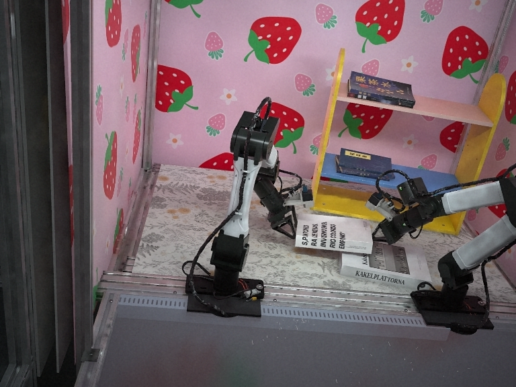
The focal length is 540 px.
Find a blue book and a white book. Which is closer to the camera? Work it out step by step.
Blue book: at (372, 160), depth ~ 187.8 cm
White book: at (336, 228), depth ~ 161.2 cm
Depths: 161.2 < 187.8
Closer to the camera: white book
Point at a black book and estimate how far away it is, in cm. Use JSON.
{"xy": [369, 98], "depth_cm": 168.8}
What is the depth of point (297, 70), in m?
1.955
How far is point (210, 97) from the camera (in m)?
1.977
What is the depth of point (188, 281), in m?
1.372
